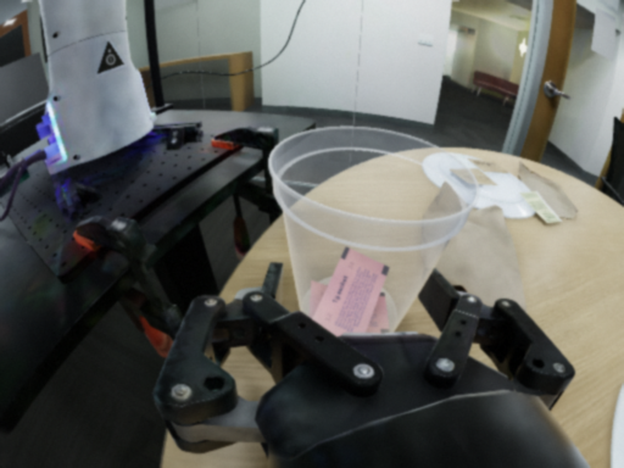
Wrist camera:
Q: Is the tan packet seen at 483,166 farther from the camera than pixel 235,436?
[A] No
[B] Yes
A: [B]
Q: What's the z-distance of the brown napkin seen at 568,209 from the camera?
[A] 30.6 cm
[B] 21.5 cm
[C] 10.5 cm
[D] 15.0 cm
A: [A]
Q: Tell me how much more distant the pale green packet seen at 538,204 is than the clear plastic cup seen at 363,195.
[A] 52.0 cm
[B] 12.7 cm
[C] 25.7 cm
[D] 105.1 cm
A: [B]
Q: Is it pixel 556,195 or pixel 139,327 that's closer to the camera?
[A] pixel 556,195
[B] pixel 139,327
A: [B]
Q: Could you estimate how far pixel 276,209 is from the camera?
[A] 37.1 cm
[B] 61.3 cm
A: [A]
